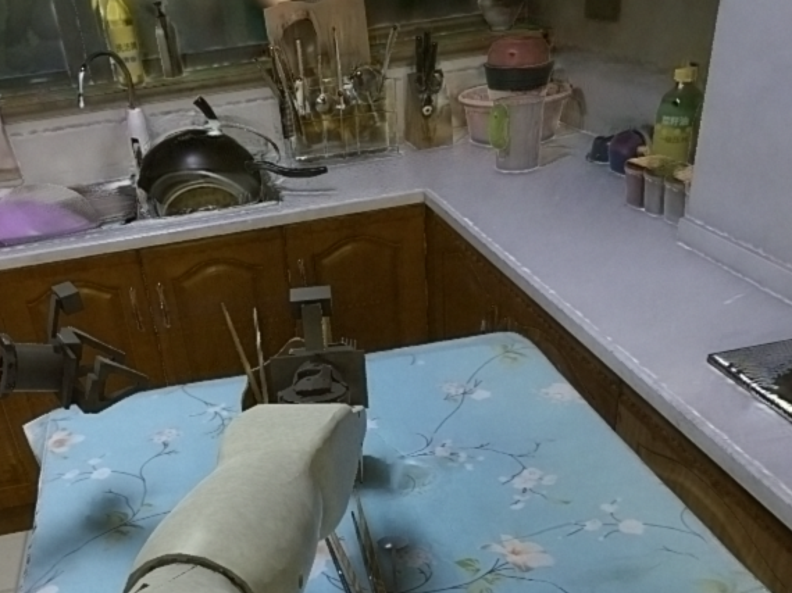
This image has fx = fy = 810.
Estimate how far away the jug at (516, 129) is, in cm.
216.7
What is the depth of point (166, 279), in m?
2.017
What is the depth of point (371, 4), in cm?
248.9
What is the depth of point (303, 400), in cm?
73.2
